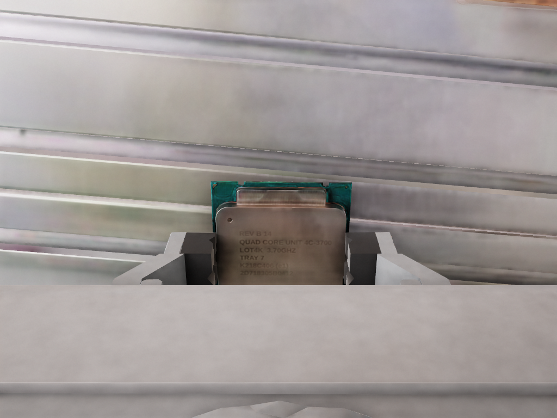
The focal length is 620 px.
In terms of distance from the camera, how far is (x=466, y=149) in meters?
0.225

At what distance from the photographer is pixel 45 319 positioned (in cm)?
14.0

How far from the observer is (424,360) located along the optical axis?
0.421 feet

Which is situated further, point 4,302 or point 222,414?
point 4,302

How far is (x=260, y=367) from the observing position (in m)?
0.126

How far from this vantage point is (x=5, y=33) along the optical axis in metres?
0.218

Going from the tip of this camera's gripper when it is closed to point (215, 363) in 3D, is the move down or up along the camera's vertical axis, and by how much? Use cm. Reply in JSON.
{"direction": "down", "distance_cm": 1.8}

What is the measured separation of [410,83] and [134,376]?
0.142m

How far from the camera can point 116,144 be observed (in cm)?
23.4

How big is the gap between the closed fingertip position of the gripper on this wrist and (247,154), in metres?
0.045

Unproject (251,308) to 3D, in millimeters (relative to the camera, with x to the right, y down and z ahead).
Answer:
(-6, 23, 145)

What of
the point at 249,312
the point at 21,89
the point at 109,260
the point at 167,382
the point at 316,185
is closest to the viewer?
the point at 167,382

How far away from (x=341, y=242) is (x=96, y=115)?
99 millimetres

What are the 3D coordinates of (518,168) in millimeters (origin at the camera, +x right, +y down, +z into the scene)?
(89, -15, 228)

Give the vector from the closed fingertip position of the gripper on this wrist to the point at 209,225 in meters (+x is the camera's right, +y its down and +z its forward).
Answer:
(-0.027, -0.007, 0.028)

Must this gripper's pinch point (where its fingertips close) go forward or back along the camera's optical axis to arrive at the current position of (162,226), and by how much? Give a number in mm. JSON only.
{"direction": "forward", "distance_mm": 28}

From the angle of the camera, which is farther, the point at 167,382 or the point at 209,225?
the point at 209,225

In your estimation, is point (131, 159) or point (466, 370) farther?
point (131, 159)

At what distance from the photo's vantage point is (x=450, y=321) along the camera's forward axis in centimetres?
14.0

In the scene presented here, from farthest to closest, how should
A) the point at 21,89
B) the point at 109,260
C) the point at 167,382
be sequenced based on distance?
1. the point at 109,260
2. the point at 21,89
3. the point at 167,382

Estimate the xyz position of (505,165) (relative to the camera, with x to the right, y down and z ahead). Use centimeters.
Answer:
(8.4, -1.6, 22.8)

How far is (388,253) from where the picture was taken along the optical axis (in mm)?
187

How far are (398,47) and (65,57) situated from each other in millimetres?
115

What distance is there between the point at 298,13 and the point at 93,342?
5.07 inches

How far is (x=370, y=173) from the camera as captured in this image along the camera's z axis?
23.8 cm

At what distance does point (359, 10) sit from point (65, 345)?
142 millimetres

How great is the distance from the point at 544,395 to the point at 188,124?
5.80 inches
